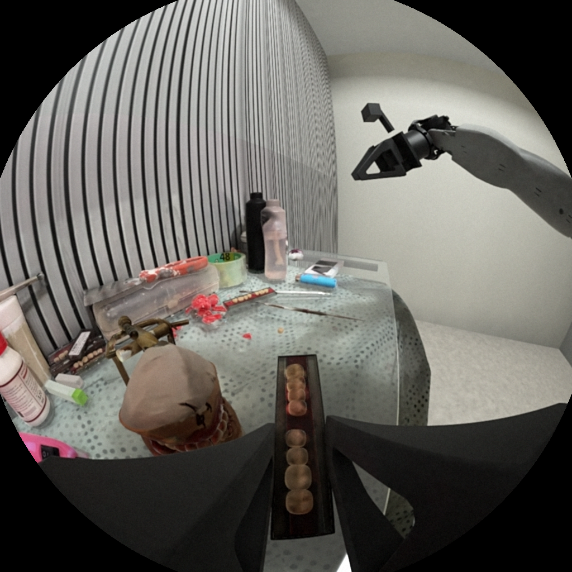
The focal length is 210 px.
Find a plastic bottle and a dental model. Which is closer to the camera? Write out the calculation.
Plastic bottle: pixel (272, 217), depth ≈ 36.0 cm
Dental model: pixel (167, 413), depth ≈ 7.1 cm
Comparison: 7.1 < 36.0
Answer: dental model
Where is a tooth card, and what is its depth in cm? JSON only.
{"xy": [296, 454], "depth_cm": 5.8}
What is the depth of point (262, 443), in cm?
3.8
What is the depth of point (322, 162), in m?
1.174
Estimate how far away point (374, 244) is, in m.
1.708
